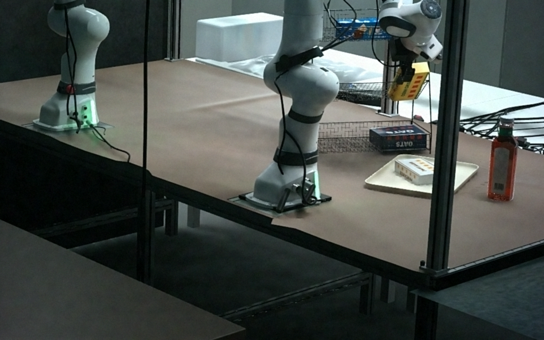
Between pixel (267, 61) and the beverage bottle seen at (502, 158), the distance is 6.3 ft.
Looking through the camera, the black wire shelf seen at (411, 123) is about 15.3 ft away.
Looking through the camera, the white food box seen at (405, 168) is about 13.9 ft away.
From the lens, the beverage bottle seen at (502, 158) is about 13.2 ft away.
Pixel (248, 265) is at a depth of 18.5 ft.
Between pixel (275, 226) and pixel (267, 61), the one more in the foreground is pixel (275, 226).
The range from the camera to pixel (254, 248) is 19.1 ft.
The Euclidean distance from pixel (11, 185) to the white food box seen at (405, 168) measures 6.1 ft.
